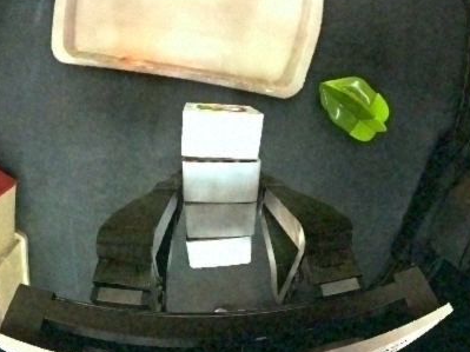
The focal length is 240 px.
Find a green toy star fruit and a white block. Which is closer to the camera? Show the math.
Green toy star fruit: pixel (368, 126), depth ≈ 17.8 cm
White block: pixel (210, 224), depth ≈ 12.4 cm
Compare the depths: 12.4 < 17.8
Closer: white block
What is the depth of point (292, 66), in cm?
18.1
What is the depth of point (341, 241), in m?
0.072
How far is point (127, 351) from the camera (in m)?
0.066
